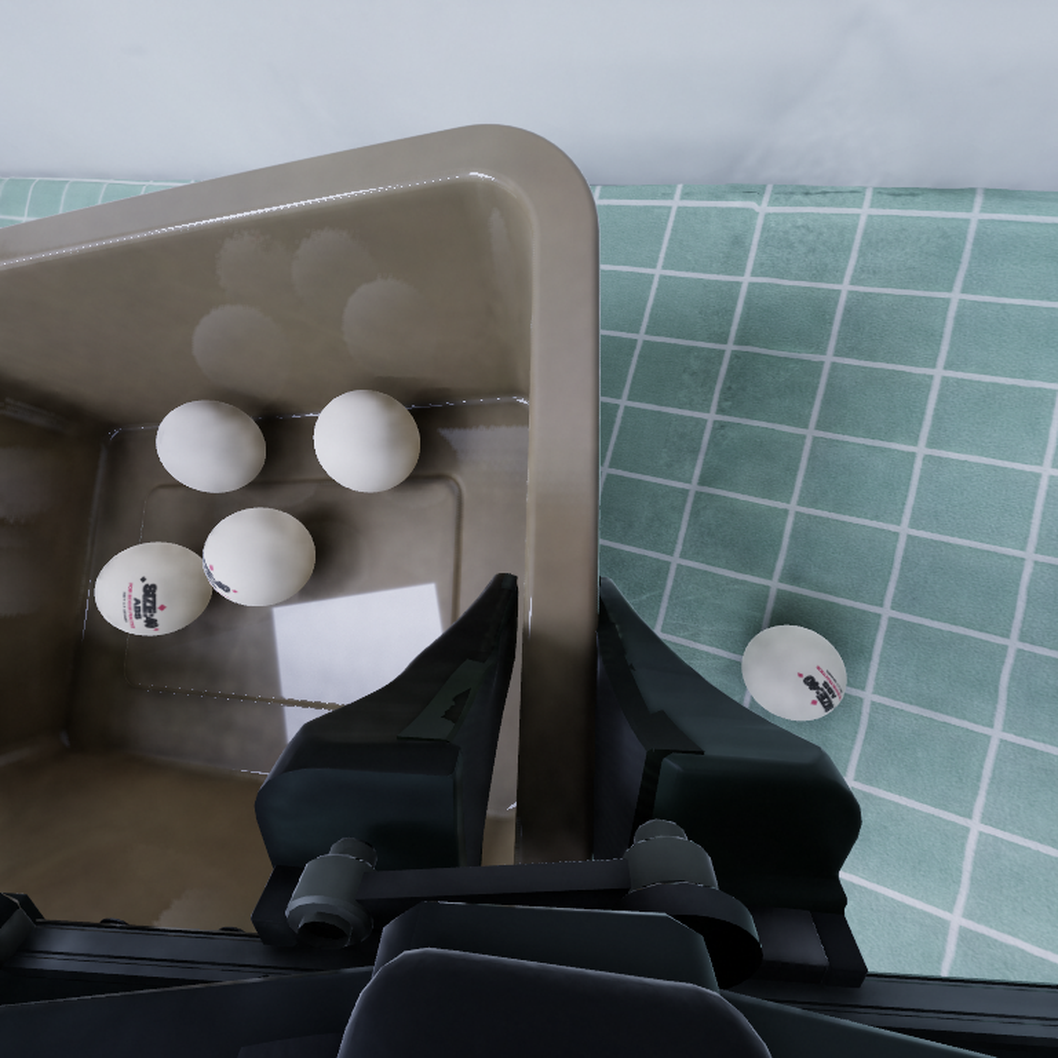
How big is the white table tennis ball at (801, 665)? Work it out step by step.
True size ≈ 3.9 cm
Edge pixels: (761, 705), (827, 640)
Apparent size = √((827 - 761)² + (705 - 640)²) = 93 px
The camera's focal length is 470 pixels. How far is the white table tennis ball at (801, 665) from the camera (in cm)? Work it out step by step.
Depth = focal length · true size / apparent size = 470 · 3.9 / 93 = 19.7 cm
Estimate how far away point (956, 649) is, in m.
0.210
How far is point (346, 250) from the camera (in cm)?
13.6
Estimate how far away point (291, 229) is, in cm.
13.1
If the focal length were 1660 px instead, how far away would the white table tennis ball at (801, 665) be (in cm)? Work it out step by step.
Depth = focal length · true size / apparent size = 1660 · 3.9 / 93 = 69.6 cm
